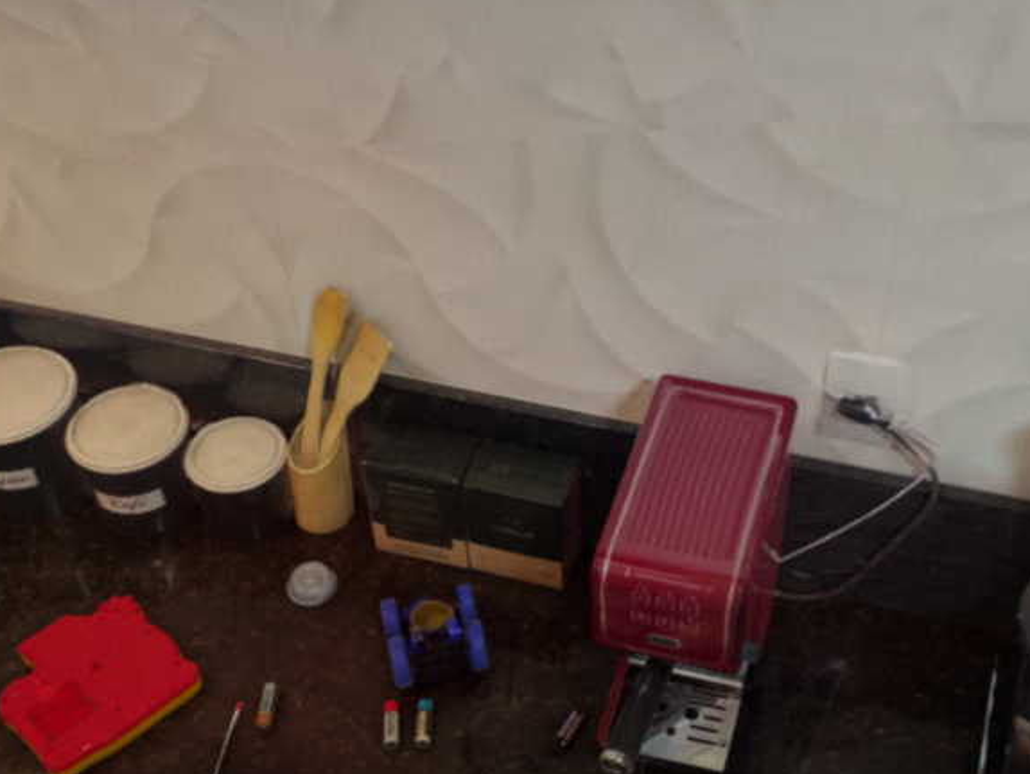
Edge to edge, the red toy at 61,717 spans 0.17 m.
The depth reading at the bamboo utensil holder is 1.64 m.
